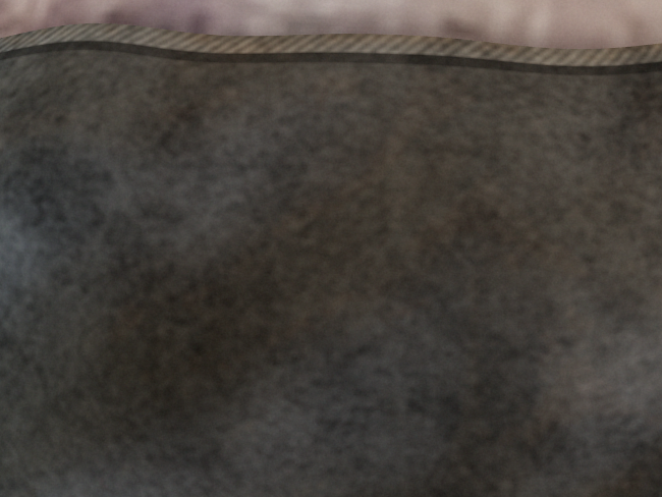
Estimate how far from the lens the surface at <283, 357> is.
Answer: 9.3 centimeters
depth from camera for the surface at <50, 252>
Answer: 10.2 centimeters
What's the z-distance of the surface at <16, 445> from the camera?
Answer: 9.8 centimeters
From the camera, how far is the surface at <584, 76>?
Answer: 10.0 centimeters
